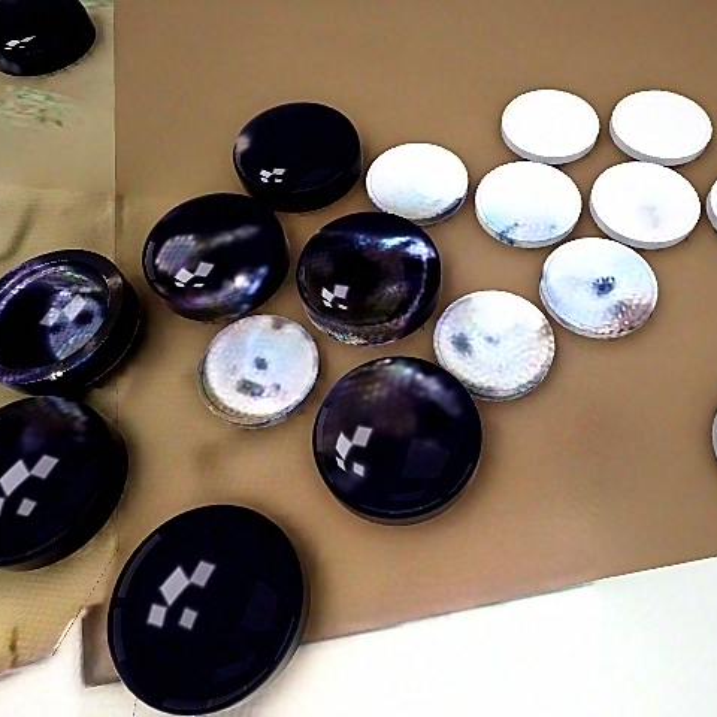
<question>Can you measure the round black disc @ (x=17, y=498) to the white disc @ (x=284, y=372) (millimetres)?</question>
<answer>Around 99 mm.</answer>
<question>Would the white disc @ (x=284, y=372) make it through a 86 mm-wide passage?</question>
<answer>Yes.</answer>
